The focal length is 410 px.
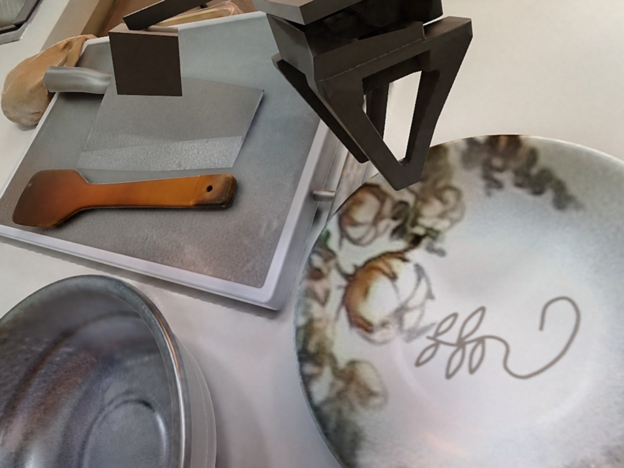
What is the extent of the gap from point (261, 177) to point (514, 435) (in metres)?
0.23

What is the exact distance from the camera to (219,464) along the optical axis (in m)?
0.26

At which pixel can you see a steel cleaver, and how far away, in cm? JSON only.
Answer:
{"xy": [116, 134], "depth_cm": 41.4}

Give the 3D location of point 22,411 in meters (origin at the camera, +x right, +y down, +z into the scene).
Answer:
(-0.226, 0.138, 0.317)

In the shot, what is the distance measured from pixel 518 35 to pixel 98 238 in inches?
15.00

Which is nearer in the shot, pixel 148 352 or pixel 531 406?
pixel 531 406

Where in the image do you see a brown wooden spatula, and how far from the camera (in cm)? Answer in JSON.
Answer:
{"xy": [53, 206], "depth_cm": 40.4}

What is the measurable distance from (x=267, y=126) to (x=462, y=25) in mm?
200

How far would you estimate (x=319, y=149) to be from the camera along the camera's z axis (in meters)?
0.30

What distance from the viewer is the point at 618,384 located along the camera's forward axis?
181 mm

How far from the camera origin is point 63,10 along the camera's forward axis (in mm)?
675

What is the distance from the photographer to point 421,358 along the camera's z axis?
0.22m

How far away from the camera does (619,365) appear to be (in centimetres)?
18.3

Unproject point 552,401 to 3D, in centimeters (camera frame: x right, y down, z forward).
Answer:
(11.3, 7.9, 19.2)

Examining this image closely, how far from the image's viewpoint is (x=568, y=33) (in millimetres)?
278

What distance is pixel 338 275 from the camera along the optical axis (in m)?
0.23

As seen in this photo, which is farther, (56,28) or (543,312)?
(56,28)

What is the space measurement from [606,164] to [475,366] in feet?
0.38

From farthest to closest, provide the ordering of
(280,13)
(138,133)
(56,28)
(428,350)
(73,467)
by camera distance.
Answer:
(56,28)
(138,133)
(73,467)
(428,350)
(280,13)
